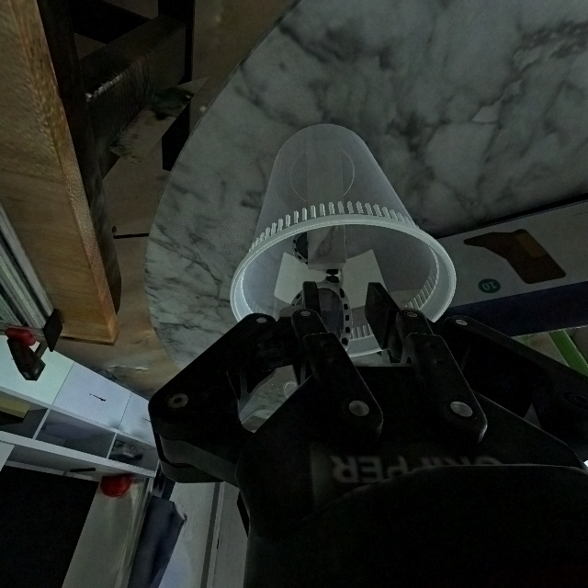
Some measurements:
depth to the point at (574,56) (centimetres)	19
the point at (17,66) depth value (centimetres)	21
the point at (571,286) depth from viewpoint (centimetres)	21
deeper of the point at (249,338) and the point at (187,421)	point at (249,338)
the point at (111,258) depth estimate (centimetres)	45
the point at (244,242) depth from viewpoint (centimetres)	31
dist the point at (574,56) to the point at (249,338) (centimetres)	27
